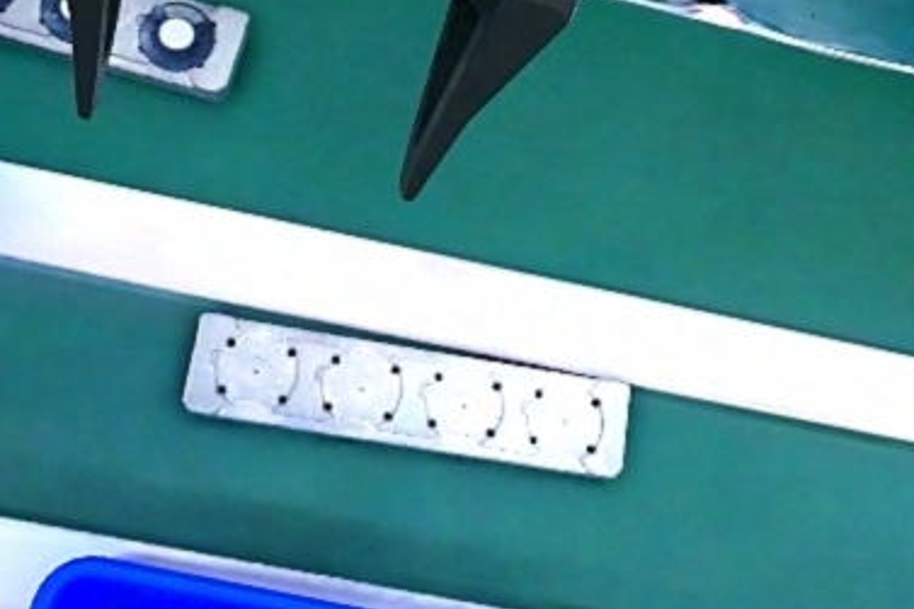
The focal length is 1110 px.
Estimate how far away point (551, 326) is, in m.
0.561
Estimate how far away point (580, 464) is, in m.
0.537
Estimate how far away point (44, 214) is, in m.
0.535
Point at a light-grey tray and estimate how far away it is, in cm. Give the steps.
Pixel: (270, 362)
Endpoints: (191, 361), (625, 433)
Apparent size = √((625 - 191)² + (433 - 361)²) = 440 px
True size ≈ 21.1 cm
Depth = focal length · true size / apparent size = 1110 · 21.1 / 440 = 53.2 cm
